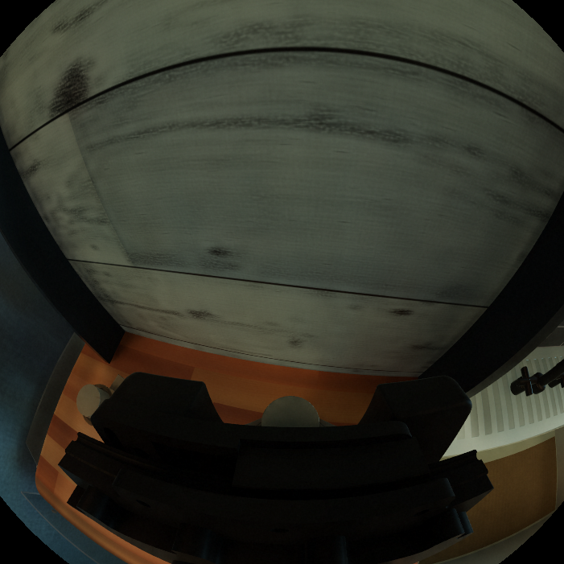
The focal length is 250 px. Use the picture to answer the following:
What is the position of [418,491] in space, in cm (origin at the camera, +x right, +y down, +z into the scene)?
(1.8, 2.8, 2.1)

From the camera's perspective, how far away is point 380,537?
23 millimetres

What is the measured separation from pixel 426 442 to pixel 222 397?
0.200 metres

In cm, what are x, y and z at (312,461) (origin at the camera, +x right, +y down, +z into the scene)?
(0.4, 2.7, 3.0)

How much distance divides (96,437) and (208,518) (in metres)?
0.263

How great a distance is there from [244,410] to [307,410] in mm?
109

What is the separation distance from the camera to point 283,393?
207 millimetres

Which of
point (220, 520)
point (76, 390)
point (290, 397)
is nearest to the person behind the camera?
point (220, 520)

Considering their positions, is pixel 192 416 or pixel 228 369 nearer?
pixel 192 416

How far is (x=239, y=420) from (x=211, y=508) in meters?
0.196

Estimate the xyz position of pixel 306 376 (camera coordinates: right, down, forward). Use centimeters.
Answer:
(2.3, 8.8, 21.8)

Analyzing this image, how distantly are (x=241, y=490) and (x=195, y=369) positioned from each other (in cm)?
22.0

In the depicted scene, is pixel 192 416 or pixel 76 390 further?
pixel 76 390

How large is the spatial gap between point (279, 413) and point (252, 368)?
11.8 cm

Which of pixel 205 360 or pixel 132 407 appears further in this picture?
pixel 205 360

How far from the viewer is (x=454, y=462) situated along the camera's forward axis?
29 mm

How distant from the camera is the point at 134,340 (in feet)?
0.798

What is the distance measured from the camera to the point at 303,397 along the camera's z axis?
0.672 ft

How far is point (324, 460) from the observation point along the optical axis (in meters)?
0.030

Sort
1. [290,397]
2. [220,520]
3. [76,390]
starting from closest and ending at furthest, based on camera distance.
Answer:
[220,520]
[290,397]
[76,390]

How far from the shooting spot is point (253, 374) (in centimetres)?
22.1

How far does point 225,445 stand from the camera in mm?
31

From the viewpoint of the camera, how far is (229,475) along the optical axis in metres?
0.037
